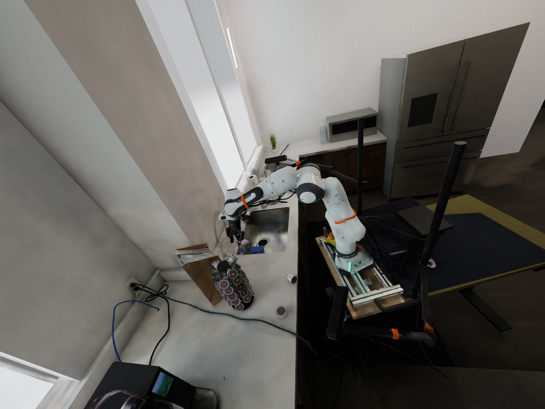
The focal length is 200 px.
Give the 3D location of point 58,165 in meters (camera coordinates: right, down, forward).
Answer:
(-1.082, -0.198, 0.990)

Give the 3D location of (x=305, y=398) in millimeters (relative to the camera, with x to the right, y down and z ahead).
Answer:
(178, 1052, 1063)

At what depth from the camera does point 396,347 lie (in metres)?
1.525

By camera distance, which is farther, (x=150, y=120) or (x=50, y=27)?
(x=150, y=120)

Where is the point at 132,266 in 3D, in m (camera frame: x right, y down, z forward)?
(-0.929, 0.407, 1.295)

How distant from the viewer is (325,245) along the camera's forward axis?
54.63 inches

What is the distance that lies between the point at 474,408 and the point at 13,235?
2621mm

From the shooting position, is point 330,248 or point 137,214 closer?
point 137,214

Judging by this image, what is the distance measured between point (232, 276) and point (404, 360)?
150.0 cm

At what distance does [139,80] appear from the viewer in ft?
3.336

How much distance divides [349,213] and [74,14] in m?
1.391

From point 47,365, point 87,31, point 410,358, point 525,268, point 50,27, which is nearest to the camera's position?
point 50,27

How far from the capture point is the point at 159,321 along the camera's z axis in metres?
1.237

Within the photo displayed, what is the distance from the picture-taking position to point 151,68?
110.6 cm

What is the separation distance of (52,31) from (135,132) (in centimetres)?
38.3

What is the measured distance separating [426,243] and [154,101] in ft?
4.969

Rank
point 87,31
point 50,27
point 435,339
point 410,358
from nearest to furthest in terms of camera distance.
point 435,339, point 50,27, point 87,31, point 410,358

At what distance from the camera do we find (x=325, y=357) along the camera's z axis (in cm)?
158.3

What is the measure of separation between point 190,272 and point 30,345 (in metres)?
0.661

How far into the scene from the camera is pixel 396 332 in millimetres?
654

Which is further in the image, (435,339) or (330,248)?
(330,248)

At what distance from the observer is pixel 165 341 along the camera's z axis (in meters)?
1.130

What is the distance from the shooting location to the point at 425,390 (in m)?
1.316
